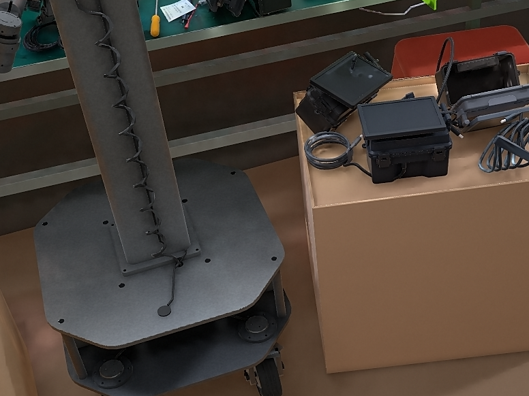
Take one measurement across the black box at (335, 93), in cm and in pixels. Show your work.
True size ≈ 21.6 cm
Endpoints: (302, 120), (378, 60)
Size in pixels = √((378 − 302)² + (120 − 60)²) = 97 px
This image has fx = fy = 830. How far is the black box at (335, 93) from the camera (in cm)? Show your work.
Depth = focal length × true size / size in pixels = 830 × 21.6 / 97 = 184.8 cm
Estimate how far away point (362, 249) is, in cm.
177.2
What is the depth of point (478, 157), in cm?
179.2
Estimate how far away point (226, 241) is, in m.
1.82
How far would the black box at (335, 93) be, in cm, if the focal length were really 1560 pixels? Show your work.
Depth = focal length × true size / size in pixels = 1560 × 21.6 / 97 = 347.4 cm
